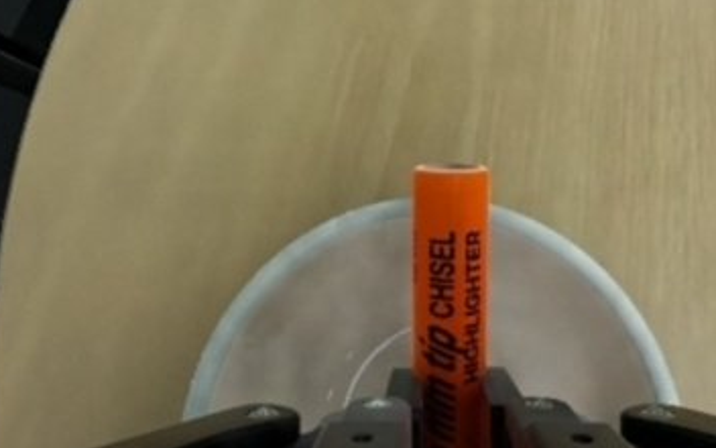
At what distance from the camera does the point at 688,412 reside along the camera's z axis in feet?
0.28

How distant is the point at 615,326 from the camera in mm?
147

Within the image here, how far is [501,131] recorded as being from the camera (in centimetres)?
23.2

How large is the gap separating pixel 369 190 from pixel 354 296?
56 millimetres

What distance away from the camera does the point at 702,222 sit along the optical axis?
208 millimetres

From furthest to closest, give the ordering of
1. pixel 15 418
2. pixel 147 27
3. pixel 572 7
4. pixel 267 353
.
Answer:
pixel 147 27 > pixel 572 7 > pixel 15 418 > pixel 267 353

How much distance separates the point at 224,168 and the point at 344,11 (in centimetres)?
9.6

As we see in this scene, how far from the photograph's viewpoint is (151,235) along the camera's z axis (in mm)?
236

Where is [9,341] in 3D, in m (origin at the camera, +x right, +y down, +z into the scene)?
(-0.132, 0.045, 0.229)

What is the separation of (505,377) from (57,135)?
225mm

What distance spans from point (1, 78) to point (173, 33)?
0.27 meters

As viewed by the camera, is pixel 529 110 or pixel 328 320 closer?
pixel 328 320

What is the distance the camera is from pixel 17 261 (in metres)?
0.24

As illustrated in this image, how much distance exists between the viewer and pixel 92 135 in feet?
0.84

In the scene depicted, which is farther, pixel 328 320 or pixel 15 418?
pixel 15 418

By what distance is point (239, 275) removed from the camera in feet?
0.74

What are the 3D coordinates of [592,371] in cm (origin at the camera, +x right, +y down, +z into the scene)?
(7.5, 4.7, 16.5)

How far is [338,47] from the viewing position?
0.26 meters

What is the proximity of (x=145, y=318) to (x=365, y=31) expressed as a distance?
158 mm

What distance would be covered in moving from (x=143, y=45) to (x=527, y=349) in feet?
0.73

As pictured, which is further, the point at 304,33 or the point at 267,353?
the point at 304,33

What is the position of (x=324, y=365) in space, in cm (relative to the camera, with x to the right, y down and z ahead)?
(-1.0, 4.9, 19.4)

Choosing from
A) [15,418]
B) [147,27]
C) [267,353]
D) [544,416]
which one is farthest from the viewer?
[147,27]
